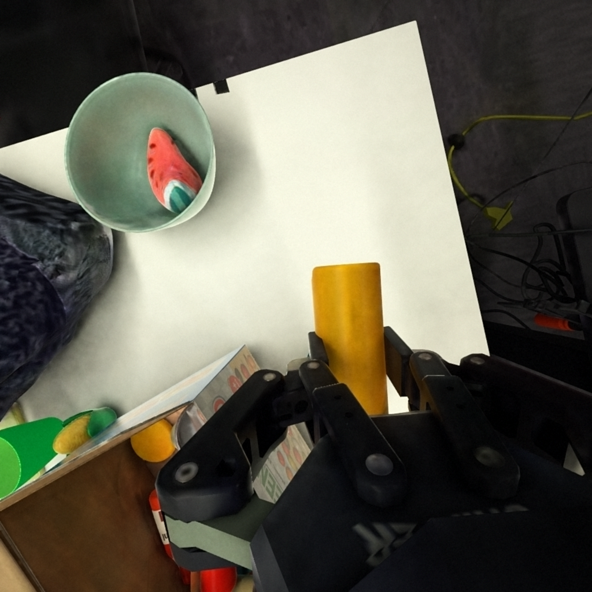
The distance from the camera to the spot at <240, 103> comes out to 0.394 metres.
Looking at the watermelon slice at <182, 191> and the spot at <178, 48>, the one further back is the spot at <178, 48>.
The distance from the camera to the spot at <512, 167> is 1.072 metres.
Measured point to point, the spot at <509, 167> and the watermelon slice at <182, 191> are 1.212 metres apart.
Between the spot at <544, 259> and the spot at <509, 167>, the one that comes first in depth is the spot at <544, 259>.
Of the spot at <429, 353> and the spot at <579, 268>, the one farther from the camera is the spot at <579, 268>.
